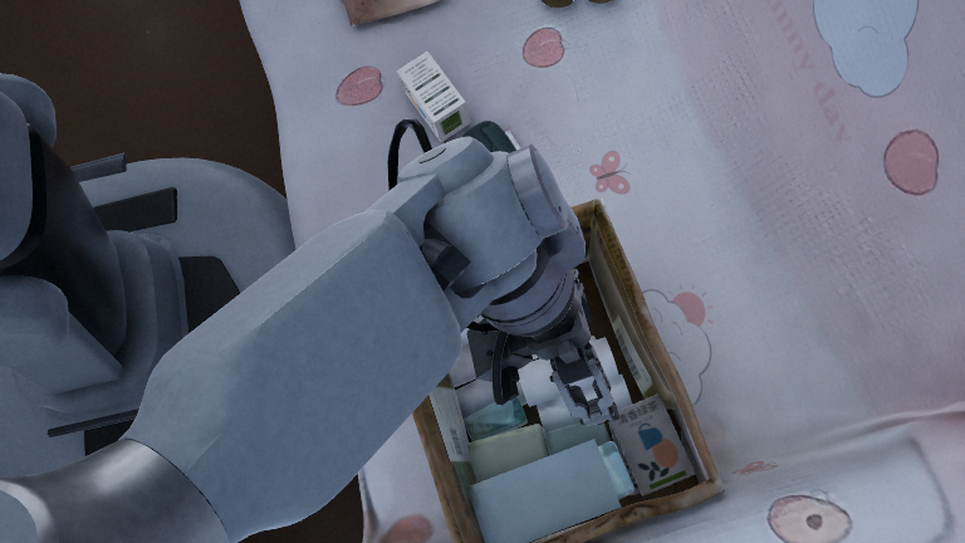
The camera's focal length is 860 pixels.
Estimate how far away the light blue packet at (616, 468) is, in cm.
81.6
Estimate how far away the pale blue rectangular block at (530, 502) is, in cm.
84.8
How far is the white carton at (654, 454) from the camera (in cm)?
84.1
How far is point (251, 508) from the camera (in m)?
0.38
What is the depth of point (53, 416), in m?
1.27
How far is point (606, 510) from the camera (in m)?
0.83
